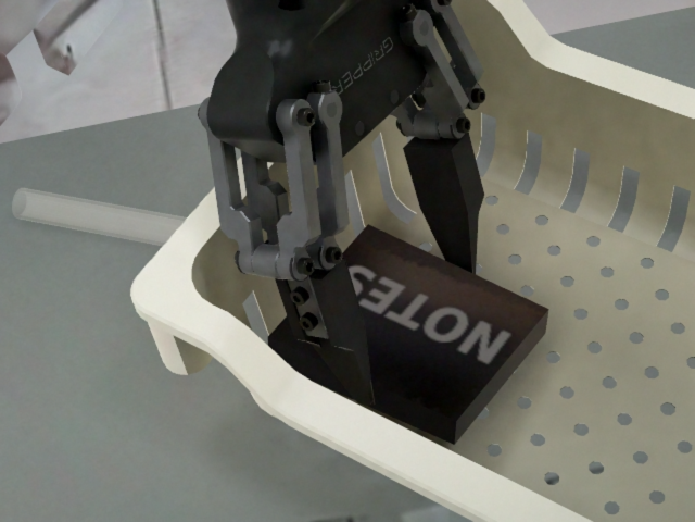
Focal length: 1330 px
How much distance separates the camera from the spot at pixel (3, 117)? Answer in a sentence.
The distance between the camera and the spot at pixel (3, 117) comes out to 63.5 in.
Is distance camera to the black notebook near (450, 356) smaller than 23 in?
Yep.
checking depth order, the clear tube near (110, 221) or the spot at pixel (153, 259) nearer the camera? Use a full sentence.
When the clear tube near (110, 221) and the spot at pixel (153, 259) are compared by distance to the camera, the closer is the spot at pixel (153, 259).
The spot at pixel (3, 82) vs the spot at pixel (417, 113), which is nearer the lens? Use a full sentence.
From the camera's viewpoint, the closer of the spot at pixel (3, 82) and the spot at pixel (417, 113) is the spot at pixel (417, 113).
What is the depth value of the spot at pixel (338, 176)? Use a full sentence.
By my estimate, the spot at pixel (338, 176) is 15.4 in from the camera.
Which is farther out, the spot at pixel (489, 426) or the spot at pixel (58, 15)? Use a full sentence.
Given the spot at pixel (489, 426) and the spot at pixel (58, 15), the farther one from the lens is the spot at pixel (58, 15).
